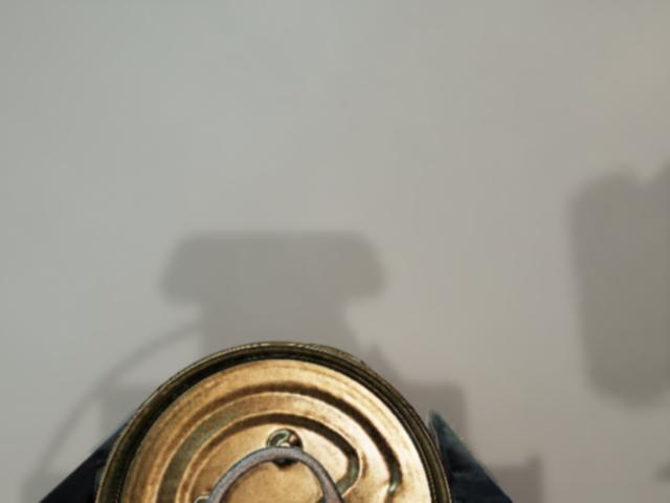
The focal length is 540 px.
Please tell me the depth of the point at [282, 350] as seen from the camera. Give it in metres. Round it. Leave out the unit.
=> 0.09
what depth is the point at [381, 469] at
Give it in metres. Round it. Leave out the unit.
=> 0.09
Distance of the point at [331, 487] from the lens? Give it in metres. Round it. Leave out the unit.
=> 0.08
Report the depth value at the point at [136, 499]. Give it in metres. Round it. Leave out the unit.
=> 0.08
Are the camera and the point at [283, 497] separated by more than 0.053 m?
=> yes
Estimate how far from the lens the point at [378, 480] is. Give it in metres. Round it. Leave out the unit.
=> 0.09
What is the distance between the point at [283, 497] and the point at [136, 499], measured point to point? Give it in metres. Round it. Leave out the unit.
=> 0.02
